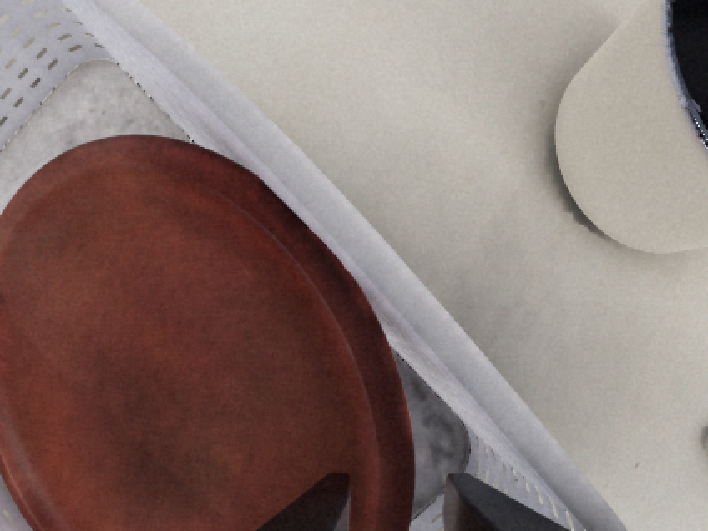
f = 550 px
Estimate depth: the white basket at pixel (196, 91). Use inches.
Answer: 3.1 inches.
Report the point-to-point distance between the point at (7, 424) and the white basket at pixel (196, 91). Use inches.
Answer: 5.6 inches.
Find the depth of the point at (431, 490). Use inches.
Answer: 6.3 inches.
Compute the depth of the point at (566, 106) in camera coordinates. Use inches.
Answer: 5.8 inches.
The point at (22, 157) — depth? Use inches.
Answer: 6.8 inches.
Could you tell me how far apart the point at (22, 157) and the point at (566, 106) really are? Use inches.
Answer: 7.2 inches.
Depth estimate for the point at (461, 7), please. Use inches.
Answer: 6.8 inches.
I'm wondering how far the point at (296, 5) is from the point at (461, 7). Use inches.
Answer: 2.2 inches.
